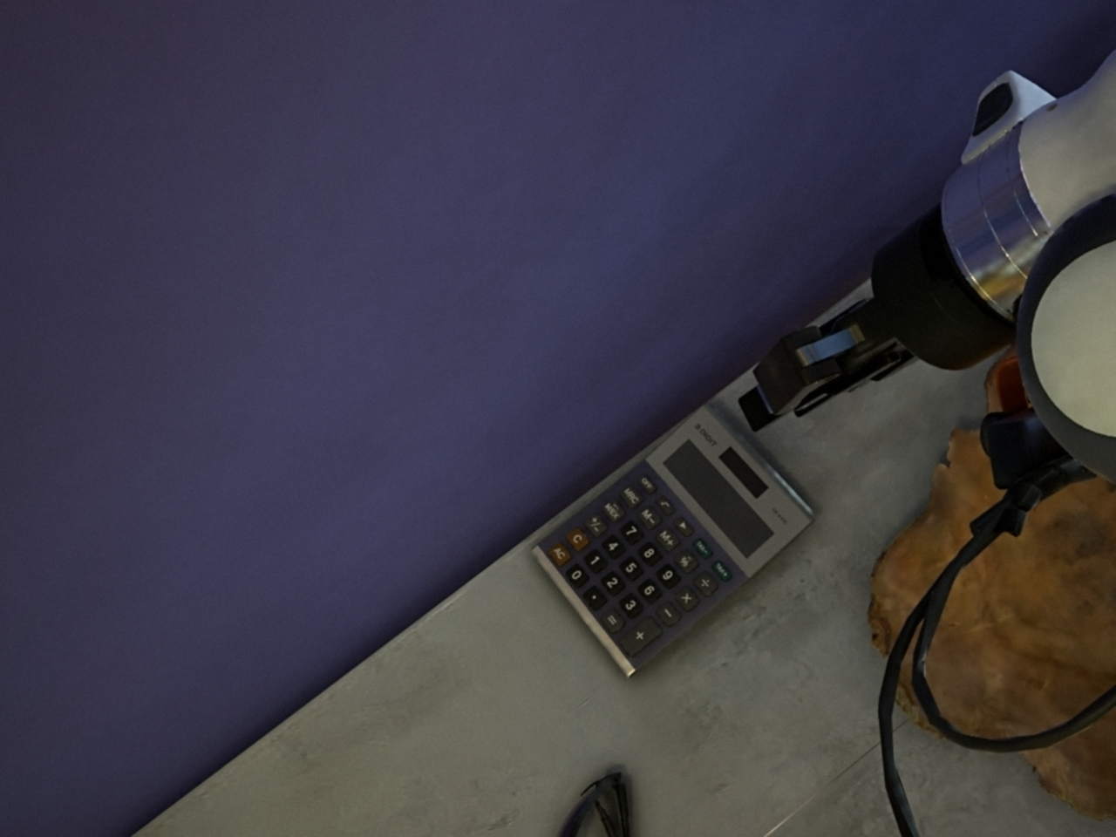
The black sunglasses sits 67.2 centimeters from the camera.
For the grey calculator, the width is 10.0 centimeters.
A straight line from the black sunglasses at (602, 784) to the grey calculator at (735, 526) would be 16.5 centimeters long.
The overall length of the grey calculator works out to 14.1 centimeters.
